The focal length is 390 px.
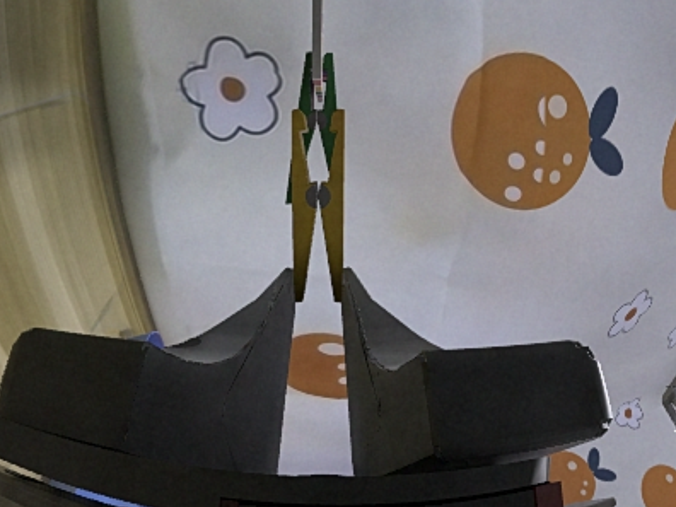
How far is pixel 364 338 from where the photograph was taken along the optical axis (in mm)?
81

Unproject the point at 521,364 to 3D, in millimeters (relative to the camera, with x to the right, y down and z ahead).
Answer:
(17, 10, 33)

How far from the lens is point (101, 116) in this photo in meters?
0.317

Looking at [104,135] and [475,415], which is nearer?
[475,415]

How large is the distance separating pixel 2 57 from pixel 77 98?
10.2cm

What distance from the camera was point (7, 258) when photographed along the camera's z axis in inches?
7.96

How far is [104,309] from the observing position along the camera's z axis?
1.113 ft

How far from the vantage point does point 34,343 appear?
3.3 cm

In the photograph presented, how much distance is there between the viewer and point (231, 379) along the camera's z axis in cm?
6.4

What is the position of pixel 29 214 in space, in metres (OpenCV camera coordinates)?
(-0.229, -0.028, 0.226)

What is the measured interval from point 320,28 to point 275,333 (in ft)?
0.297

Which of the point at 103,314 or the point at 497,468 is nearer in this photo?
the point at 497,468

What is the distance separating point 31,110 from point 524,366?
1.075ft

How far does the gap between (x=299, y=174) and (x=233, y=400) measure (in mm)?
88

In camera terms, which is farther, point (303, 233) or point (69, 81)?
point (69, 81)

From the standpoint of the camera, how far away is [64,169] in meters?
0.266

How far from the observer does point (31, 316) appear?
227 millimetres
